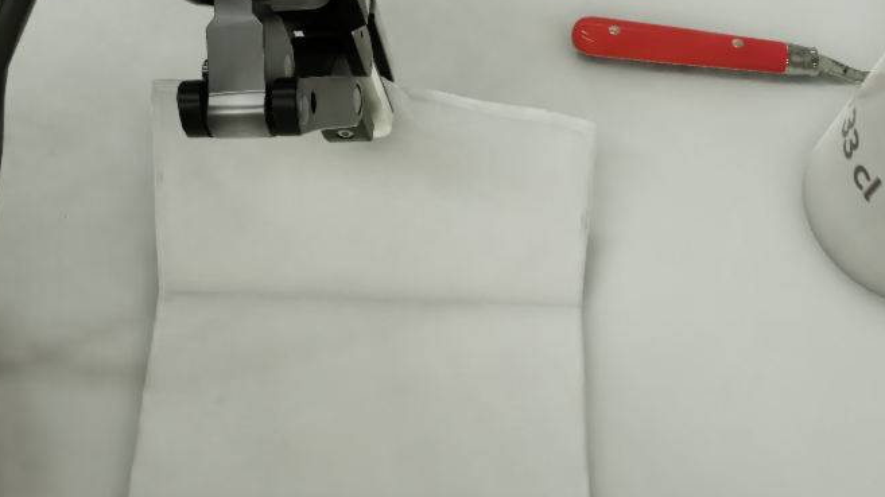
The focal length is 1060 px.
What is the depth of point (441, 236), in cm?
35.3
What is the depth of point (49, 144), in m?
0.38
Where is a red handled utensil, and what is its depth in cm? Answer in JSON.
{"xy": [676, 41], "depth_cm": 42.3}
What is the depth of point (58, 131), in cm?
38.4
